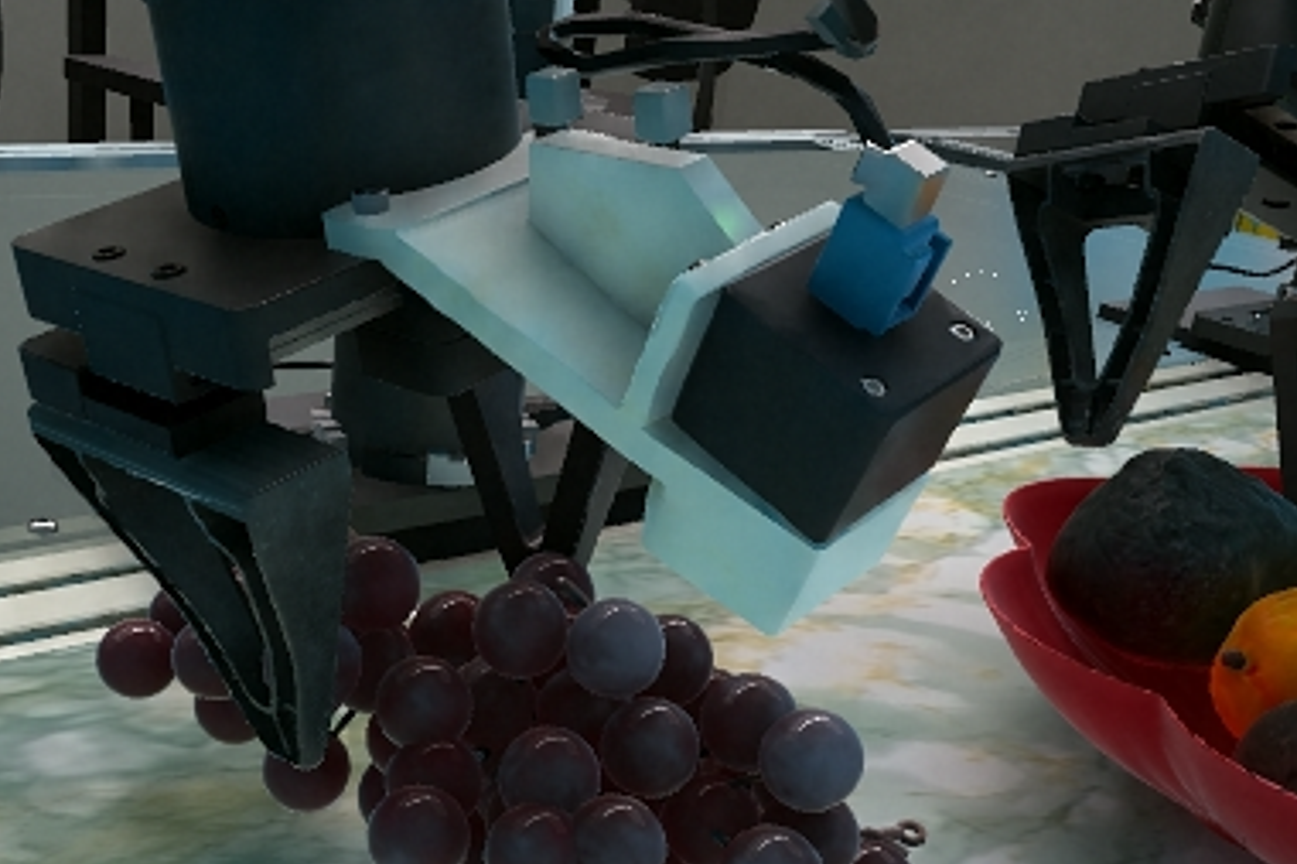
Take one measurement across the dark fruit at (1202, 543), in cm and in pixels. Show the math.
True span ≈ 5.9 cm
Opposite edges: (1101, 645), (1264, 482)
Span in the image = sqrt((1264 - 1101)^2 + (645 - 482)^2) = 231 px
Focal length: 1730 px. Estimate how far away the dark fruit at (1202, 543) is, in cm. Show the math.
Depth = focal length * true span / span in the image = 1730 * 5.9 / 231 = 44.2 cm
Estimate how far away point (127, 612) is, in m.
0.486
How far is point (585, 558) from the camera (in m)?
0.350
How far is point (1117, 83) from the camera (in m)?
0.453
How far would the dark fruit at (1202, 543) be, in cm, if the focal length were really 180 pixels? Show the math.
Depth = focal length * true span / span in the image = 180 * 5.9 / 231 = 4.6 cm
